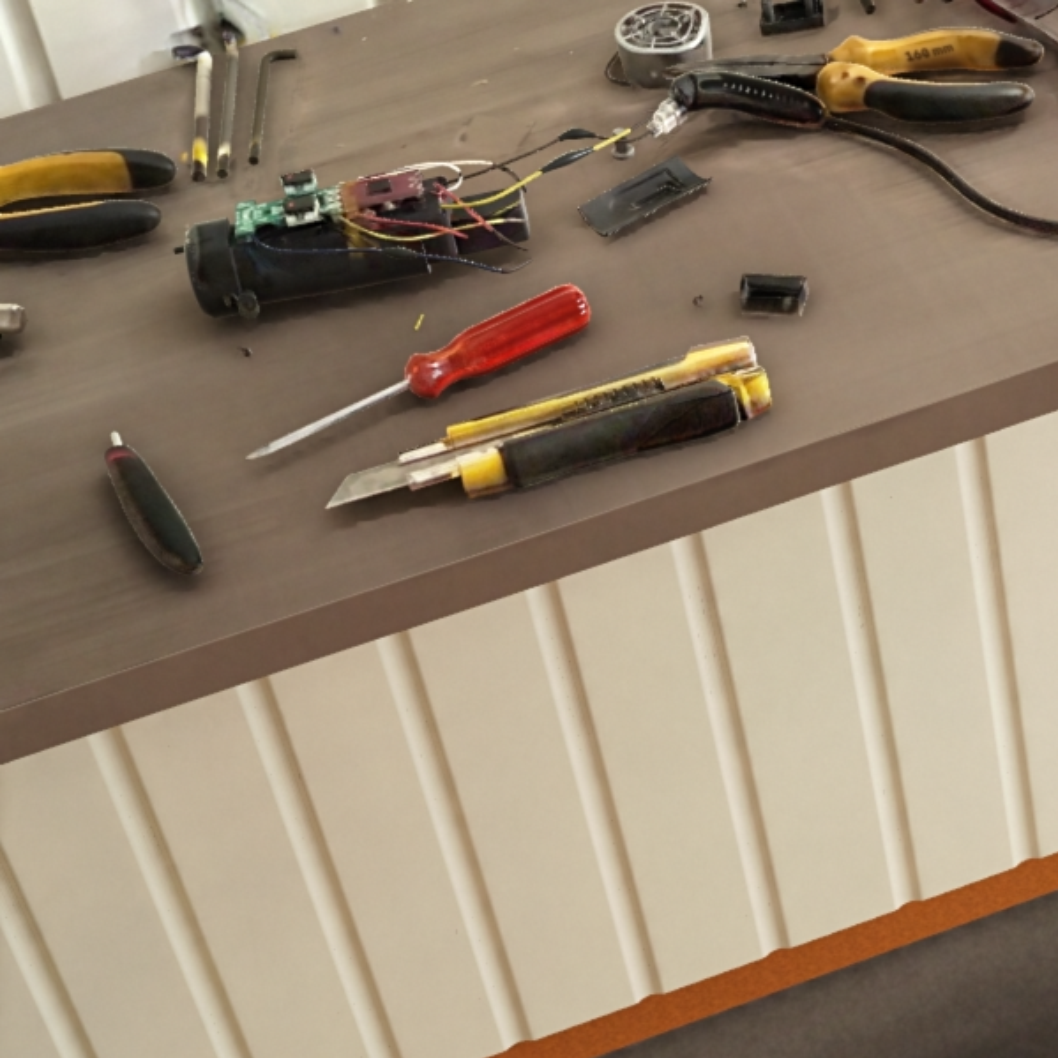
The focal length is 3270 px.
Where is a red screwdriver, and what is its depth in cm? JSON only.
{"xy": [537, 313], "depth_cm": 132.4}
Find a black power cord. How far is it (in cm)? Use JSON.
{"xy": [705, 85], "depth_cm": 140.3}
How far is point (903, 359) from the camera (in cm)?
130.4
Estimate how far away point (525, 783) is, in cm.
190.0
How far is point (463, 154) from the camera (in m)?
1.447
